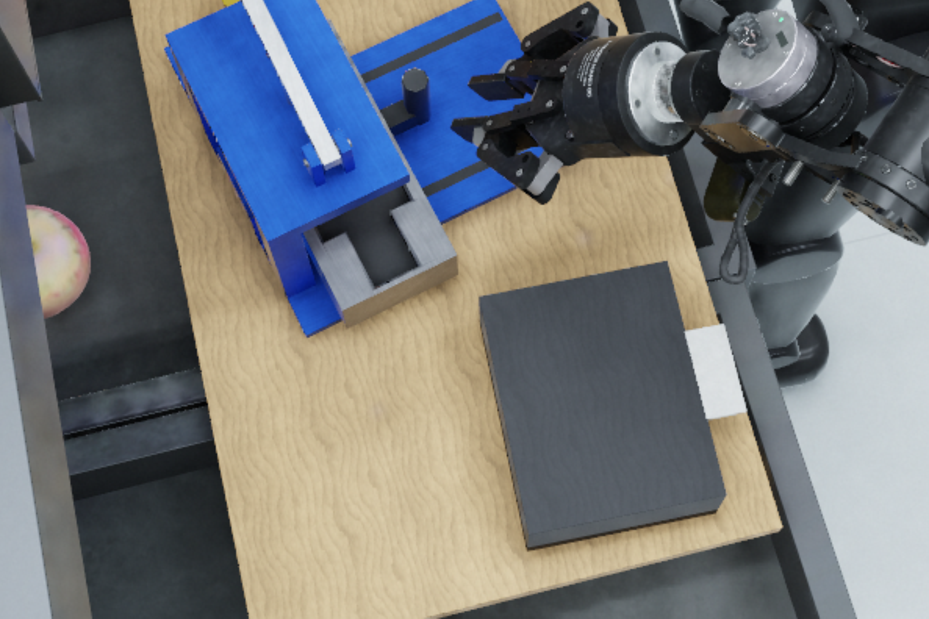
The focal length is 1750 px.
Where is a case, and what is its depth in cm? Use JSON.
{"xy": [554, 350], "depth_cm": 114.0}
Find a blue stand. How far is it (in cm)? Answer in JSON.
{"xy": [299, 130], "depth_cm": 113.1}
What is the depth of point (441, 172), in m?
1.24
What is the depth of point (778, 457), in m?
1.19
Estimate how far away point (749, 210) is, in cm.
105.4
